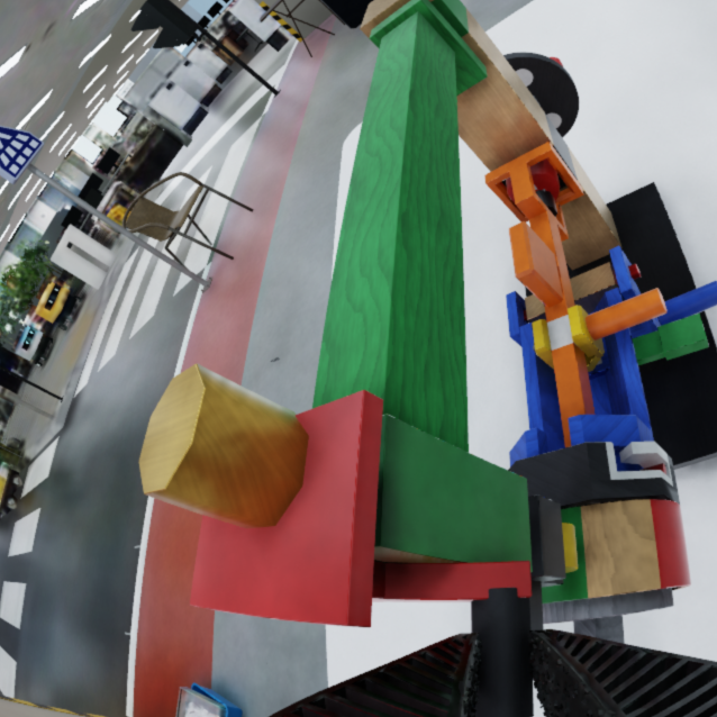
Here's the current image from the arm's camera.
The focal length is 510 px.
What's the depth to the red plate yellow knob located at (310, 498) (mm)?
That's 81 mm.
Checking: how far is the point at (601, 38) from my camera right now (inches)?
Roughly 18.8 in.
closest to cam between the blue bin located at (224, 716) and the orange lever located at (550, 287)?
The orange lever is the nearer one.
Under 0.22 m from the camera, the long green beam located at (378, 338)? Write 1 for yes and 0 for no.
1
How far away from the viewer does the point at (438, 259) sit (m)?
It's about 0.140 m away.
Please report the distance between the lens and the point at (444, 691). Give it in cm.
Estimated at 6.9 cm.
